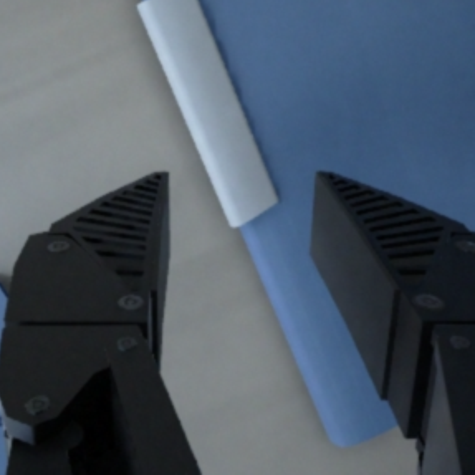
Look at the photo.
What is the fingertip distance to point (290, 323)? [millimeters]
approx. 80 millimetres

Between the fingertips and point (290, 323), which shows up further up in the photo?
the fingertips

